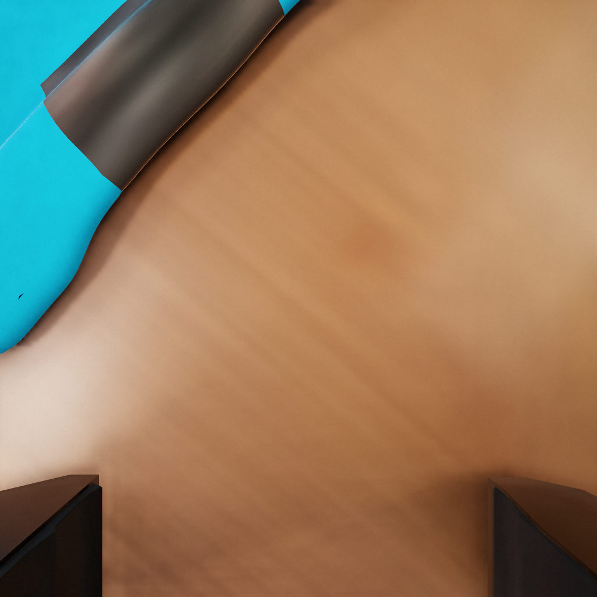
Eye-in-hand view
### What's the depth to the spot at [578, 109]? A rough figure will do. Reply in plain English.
Looks like 7cm.

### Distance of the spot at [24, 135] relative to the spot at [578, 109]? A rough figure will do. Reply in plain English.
Around 8cm.

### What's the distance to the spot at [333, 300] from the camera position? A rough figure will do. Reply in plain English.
Roughly 7cm.

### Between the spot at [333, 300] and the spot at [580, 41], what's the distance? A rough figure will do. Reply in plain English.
Roughly 5cm in a straight line.

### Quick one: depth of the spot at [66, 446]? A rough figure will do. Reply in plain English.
7cm.

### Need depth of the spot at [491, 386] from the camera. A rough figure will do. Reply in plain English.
Roughly 7cm.

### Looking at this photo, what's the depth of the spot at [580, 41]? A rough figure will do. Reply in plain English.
The depth is 7cm.

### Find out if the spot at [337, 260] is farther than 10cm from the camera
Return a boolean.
False

